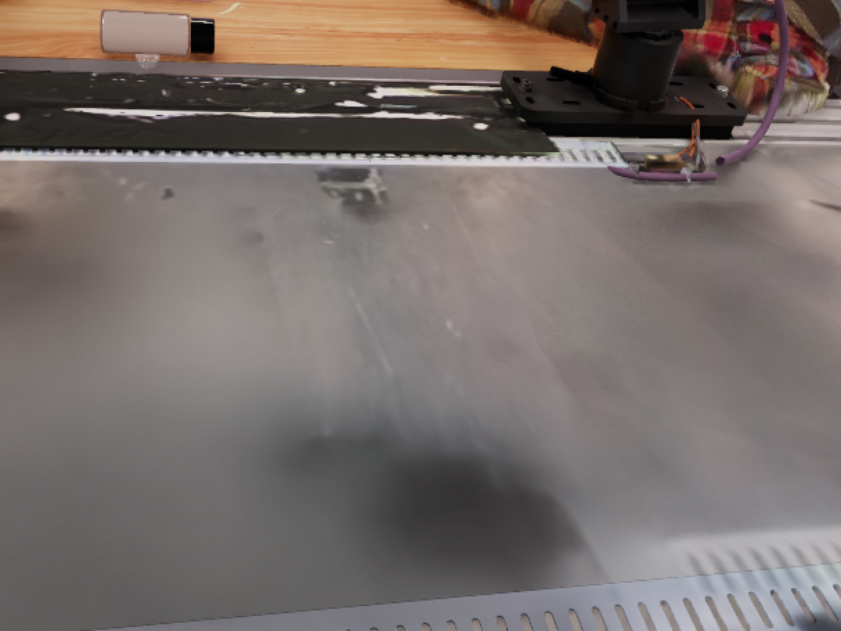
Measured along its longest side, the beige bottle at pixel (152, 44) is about 0.071m.
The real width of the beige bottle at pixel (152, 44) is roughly 0.046m.
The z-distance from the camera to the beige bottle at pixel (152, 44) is 0.804m.
